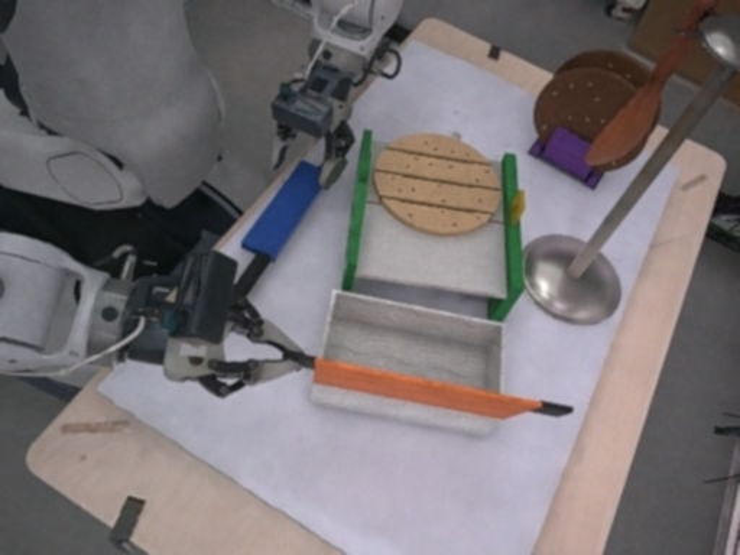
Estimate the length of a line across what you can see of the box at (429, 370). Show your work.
Actual size ≈ 13.3 cm
Opposite edges: (419, 423), (442, 310)
Size in pixels = √((442 − 419)² + (423 − 310)²) = 115 px
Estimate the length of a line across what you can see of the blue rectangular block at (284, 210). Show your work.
Actual size ≈ 5.3 cm
Opposite edges: (270, 200), (301, 222)
Size in pixels = √((301 − 270)² + (222 − 200)²) = 38 px
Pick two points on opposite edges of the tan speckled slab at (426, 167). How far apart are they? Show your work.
Actual size ≈ 16.5 cm
Opposite edges: (377, 159), (498, 179)
Size in pixels = √((498 − 377)² + (179 − 159)²) = 123 px
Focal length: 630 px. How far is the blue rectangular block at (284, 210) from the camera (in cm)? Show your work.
Distance from the camera = focal length × actual size ÷ size in pixels = 630 × 5.3 ÷ 38 = 87.9 cm
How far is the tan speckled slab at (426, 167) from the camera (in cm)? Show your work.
Distance from the camera = focal length × actual size ÷ size in pixels = 630 × 16.5 ÷ 123 = 84.5 cm
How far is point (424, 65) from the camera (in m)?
1.081
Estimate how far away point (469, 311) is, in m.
0.826
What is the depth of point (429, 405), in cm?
67.1
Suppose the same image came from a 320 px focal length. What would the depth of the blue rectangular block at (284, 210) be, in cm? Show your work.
Distance from the camera = focal length × actual size ÷ size in pixels = 320 × 5.3 ÷ 38 = 44.6 cm
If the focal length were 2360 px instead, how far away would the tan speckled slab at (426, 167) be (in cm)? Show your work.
Distance from the camera = focal length × actual size ÷ size in pixels = 2360 × 16.5 ÷ 123 = 316.6 cm
